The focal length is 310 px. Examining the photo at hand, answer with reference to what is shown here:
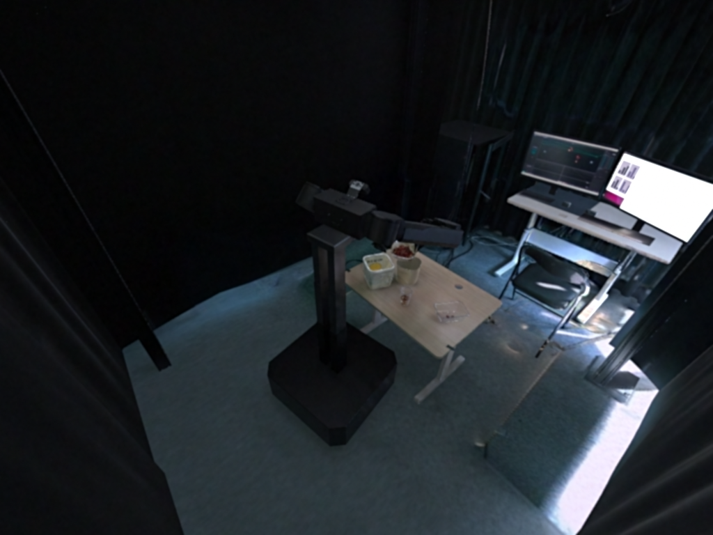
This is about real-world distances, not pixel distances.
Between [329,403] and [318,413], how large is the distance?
7.7 centimetres

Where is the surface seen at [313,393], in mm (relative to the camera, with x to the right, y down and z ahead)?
(-236, 694, 1719)

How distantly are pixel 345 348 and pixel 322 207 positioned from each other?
828 mm

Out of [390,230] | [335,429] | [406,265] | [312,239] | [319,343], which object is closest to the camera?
[390,230]

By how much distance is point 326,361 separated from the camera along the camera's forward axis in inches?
72.74

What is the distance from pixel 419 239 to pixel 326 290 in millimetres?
525

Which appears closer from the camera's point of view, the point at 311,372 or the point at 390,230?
the point at 390,230

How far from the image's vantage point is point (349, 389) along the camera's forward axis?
5.707ft

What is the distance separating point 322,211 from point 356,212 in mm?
184

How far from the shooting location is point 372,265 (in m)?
1.92

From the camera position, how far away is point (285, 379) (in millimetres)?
1782

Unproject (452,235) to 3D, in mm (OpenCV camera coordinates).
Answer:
(422, -140, 1373)

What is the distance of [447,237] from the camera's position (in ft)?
4.47

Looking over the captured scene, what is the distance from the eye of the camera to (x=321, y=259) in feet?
4.57

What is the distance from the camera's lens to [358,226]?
1245 mm

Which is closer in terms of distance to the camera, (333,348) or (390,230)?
(390,230)

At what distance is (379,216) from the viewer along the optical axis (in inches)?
46.62
